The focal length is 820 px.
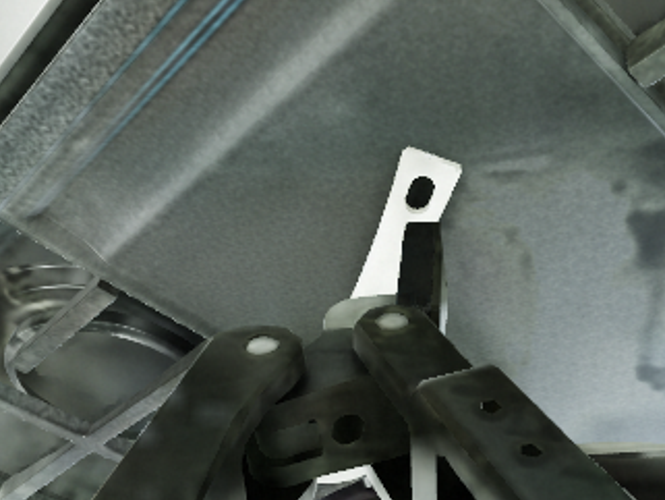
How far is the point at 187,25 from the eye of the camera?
278mm

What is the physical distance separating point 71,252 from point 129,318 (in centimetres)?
10.1

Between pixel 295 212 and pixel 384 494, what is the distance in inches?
8.60

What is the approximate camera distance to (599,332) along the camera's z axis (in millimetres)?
357

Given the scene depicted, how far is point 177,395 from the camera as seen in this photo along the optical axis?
10.8cm

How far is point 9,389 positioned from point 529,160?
1.024 ft

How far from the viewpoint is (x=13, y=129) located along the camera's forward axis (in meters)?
0.320

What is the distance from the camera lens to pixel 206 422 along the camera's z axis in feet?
0.335

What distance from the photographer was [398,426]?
12.2cm

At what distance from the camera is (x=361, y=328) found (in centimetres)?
11.9

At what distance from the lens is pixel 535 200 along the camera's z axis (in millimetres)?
308

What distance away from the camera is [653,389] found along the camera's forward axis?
380 mm

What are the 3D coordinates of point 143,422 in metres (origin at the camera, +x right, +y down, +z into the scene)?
(-0.116, 0.109, 0.544)

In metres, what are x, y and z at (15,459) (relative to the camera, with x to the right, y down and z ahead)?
(-0.203, 0.137, 0.572)

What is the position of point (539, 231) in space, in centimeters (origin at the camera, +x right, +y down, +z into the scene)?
(8.3, -0.7, 31.9)
